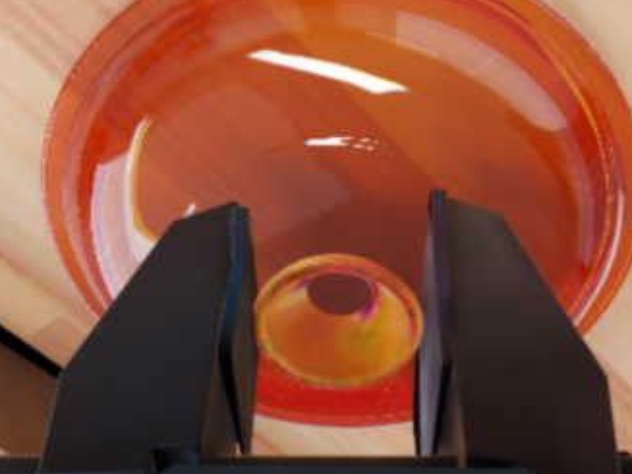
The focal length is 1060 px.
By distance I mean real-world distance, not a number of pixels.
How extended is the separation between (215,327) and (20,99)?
6.0 centimetres

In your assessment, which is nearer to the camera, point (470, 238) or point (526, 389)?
point (526, 389)

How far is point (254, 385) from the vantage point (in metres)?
0.135

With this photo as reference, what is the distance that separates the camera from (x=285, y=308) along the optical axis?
0.461 ft

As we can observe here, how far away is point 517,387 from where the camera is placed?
104 mm

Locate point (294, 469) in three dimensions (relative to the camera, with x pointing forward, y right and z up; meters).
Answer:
(0.070, -0.001, -0.015)

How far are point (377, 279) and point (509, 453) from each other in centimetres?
3.9

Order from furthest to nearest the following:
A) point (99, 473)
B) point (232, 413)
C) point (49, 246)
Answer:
point (49, 246), point (232, 413), point (99, 473)

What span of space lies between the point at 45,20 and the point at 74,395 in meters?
0.062

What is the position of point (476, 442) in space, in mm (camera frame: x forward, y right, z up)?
(97, 15, -19)

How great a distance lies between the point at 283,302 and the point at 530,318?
0.124 feet

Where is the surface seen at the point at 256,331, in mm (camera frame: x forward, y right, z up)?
(138, -8, -12)

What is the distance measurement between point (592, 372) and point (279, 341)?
4.7cm

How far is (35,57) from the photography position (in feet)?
0.487

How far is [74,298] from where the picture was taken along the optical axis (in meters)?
0.178

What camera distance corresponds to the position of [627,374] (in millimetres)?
188

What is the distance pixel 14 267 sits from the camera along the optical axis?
0.174 m

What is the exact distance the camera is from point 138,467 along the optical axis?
93 millimetres

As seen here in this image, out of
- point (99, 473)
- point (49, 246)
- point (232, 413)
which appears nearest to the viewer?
point (99, 473)

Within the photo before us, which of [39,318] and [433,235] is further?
[39,318]

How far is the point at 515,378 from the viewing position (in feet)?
0.344

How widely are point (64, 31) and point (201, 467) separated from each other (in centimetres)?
9.1

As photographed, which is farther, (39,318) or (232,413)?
(39,318)
